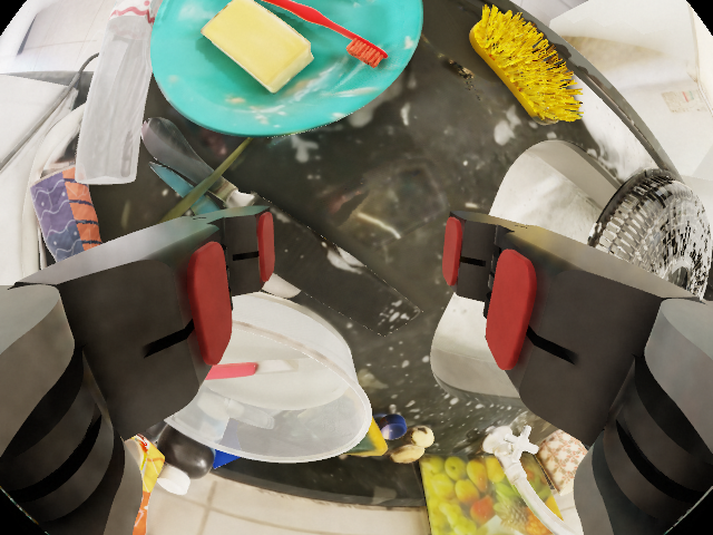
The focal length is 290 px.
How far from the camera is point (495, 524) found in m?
0.255

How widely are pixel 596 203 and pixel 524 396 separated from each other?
470mm

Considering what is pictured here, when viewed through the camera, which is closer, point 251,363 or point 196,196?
point 196,196

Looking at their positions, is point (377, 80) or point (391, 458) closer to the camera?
point (377, 80)

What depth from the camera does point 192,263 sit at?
2.57 inches

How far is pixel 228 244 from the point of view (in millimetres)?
124

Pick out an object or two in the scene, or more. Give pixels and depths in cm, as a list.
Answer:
- red toothbrush (369, 49): 17.3 cm
- white tap (490, 440): 34.4 cm
- dark grey blade (386, 314): 27.5 cm
- yellow scrub brush (521, 65): 17.9 cm
- teal handled spoon (167, 175): 21.5 cm
- black fan grille (635, 244): 22.1 cm

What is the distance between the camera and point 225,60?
19.1 cm

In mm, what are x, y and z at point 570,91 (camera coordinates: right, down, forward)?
(198, -162, 185)

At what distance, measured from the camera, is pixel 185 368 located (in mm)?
62

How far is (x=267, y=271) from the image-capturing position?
145 millimetres

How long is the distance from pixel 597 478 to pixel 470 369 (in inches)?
15.97

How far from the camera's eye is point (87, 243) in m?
0.191

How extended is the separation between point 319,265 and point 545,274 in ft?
0.674

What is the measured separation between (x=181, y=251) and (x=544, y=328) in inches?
3.57

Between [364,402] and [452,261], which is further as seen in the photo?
[364,402]

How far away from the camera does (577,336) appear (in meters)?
0.052

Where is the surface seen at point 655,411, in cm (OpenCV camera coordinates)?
(4.7, 2.3, 2.5)
